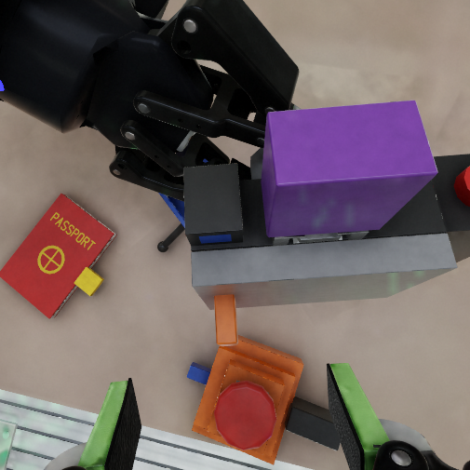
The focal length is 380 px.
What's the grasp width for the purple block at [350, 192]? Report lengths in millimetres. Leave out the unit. 54
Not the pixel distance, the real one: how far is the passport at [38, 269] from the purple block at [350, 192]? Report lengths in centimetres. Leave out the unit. 44.4
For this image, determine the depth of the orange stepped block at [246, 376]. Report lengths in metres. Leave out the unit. 0.374
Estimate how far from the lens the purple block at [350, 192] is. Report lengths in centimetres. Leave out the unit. 11.4
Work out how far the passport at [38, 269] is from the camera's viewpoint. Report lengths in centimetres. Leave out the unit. 46.1
